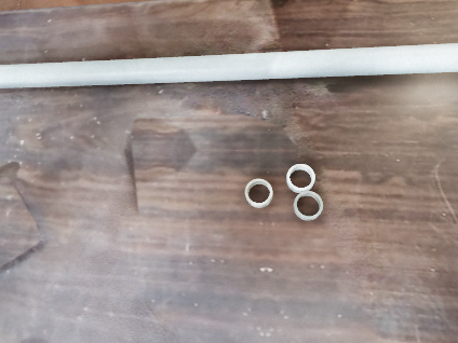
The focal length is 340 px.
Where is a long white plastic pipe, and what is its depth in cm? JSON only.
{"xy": [272, 68], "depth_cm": 28.3}
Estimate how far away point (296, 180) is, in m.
0.272
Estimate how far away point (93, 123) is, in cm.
31.5
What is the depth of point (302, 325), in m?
0.241
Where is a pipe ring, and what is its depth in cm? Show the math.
Location: (312, 179)
Endpoints: (286, 178), (315, 178)
Size in pixels = 315 − 286 = 29 px
Physical size ≈ 2.2 cm
Depth = focal length × physical size ÷ size in pixels = 340 × 2.2 ÷ 29 = 25.8 cm
